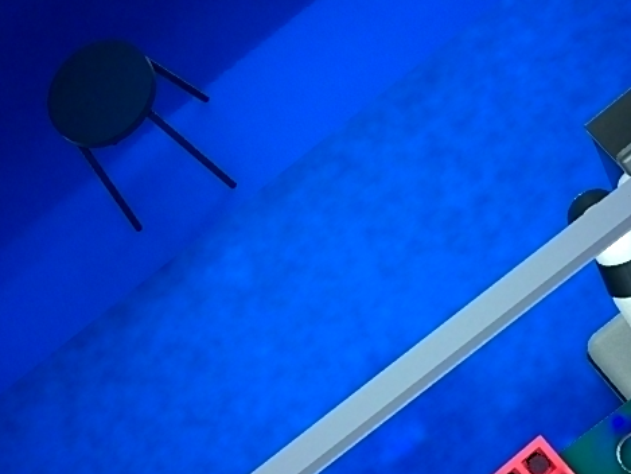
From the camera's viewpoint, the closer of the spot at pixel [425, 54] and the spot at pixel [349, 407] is the spot at pixel [349, 407].
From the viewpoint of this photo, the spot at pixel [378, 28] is 4.29 metres away.
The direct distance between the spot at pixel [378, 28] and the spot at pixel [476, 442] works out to 1.24 metres.
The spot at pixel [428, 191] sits 4.05 metres from the camera.
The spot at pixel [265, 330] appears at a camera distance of 4.06 metres.
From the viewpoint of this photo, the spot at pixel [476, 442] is 3.75 metres away.
